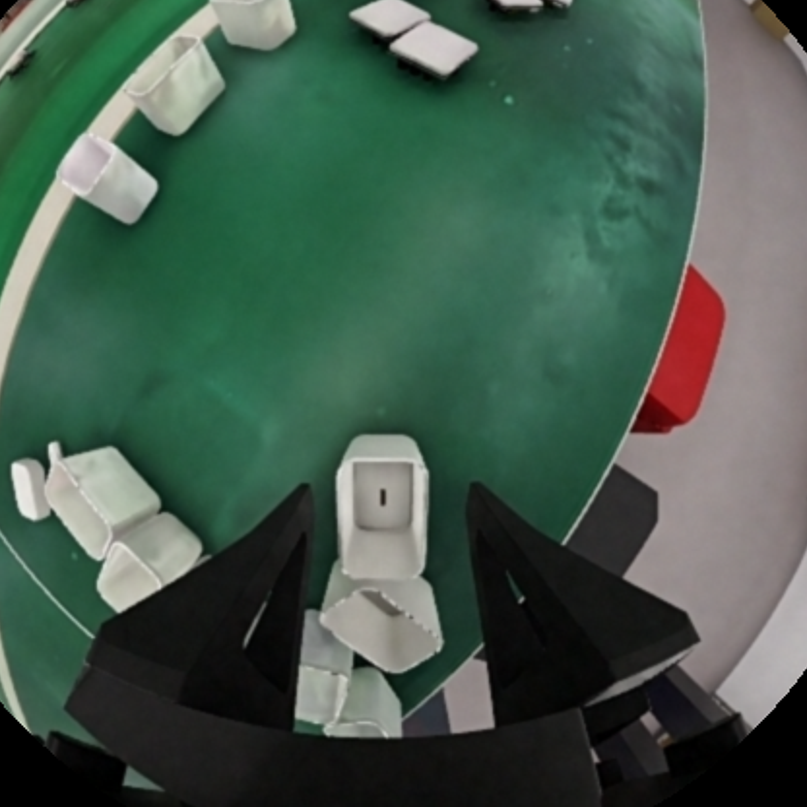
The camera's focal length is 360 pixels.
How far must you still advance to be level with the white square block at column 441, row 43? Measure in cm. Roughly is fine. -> 11 cm
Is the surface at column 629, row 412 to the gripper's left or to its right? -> right
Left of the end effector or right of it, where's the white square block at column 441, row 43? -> right
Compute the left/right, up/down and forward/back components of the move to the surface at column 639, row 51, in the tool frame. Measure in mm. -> right: 207 mm, then up: 248 mm, then forward: 168 mm
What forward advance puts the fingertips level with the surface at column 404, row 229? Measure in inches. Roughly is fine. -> 3 in
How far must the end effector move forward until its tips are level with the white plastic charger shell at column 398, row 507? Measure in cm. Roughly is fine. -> 3 cm
